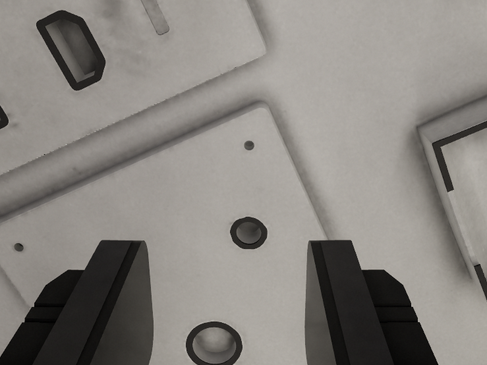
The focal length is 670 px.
The range from the camera to the spot at pixel x=435, y=99 is 22.5cm.
The spot at pixel x=296, y=290 sits 13.9cm from the gripper's fingertips.
In its own frame, the gripper should go toward the spot at pixel x=435, y=99 by 6.5cm right and 0.3cm up.
